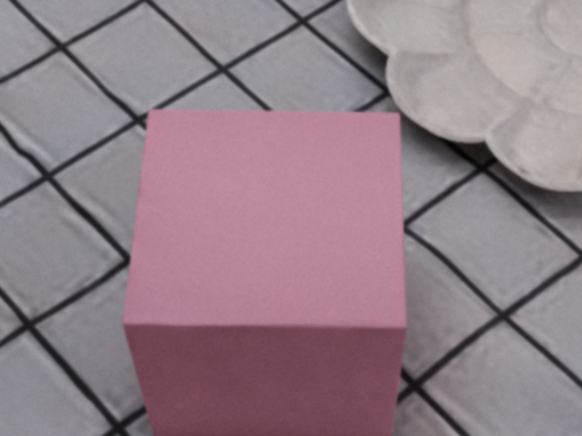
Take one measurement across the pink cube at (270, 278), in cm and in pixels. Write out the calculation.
Physical span ~ 7.0 cm
Edges: (127, 276), (405, 280)
Span in pixels = sqrt((405 - 127)**2 + (280 - 276)**2) = 278 px
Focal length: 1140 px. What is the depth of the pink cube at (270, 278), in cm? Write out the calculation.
Depth = focal length * physical span / span in pixels = 1140 * 7.0 / 278 = 28.7 cm
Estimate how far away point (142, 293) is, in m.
0.283
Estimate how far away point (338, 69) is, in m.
0.418
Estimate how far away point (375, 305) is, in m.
0.282
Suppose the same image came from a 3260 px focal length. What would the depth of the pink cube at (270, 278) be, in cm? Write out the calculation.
Depth = focal length * physical span / span in pixels = 3260 * 7.0 / 278 = 82.1 cm
